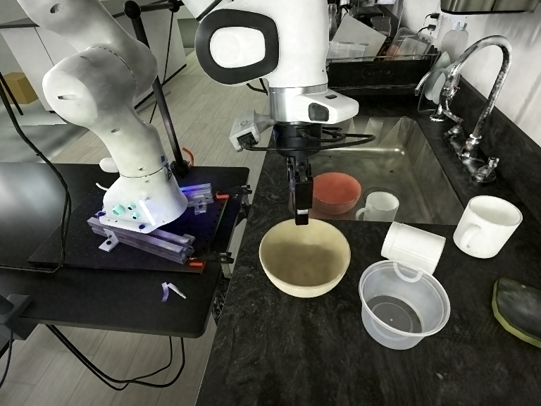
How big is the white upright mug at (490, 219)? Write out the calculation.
True span ~ 11.4 cm
Edge pixels: (472, 256), (501, 198)
Span in pixels = sqrt((501 - 472)**2 + (256 - 198)**2) = 65 px
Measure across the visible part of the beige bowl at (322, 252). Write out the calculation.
True span ~ 15.0 cm
Edge pixels: (274, 225), (335, 286)
Span in pixels = sqrt((335 - 274)**2 + (286 - 225)**2) = 86 px
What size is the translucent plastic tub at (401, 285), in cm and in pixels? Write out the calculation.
True span ~ 11.7 cm
Edge pixels: (376, 262), (422, 338)
Span in pixels = sqrt((422 - 376)**2 + (338 - 262)**2) = 89 px
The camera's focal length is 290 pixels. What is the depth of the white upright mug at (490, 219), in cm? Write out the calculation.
Distance = focal length * true span / span in pixels = 290 * 11.4 / 65 = 50.9 cm
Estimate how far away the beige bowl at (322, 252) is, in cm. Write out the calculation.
Distance = focal length * true span / span in pixels = 290 * 15.0 / 86 = 50.6 cm
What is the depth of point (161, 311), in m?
0.619
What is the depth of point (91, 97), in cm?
46.5
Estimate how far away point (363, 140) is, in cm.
35.0
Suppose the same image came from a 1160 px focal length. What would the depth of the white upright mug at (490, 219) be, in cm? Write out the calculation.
Distance = focal length * true span / span in pixels = 1160 * 11.4 / 65 = 203.4 cm
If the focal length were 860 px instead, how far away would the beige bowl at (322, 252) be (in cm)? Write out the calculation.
Distance = focal length * true span / span in pixels = 860 * 15.0 / 86 = 150.0 cm
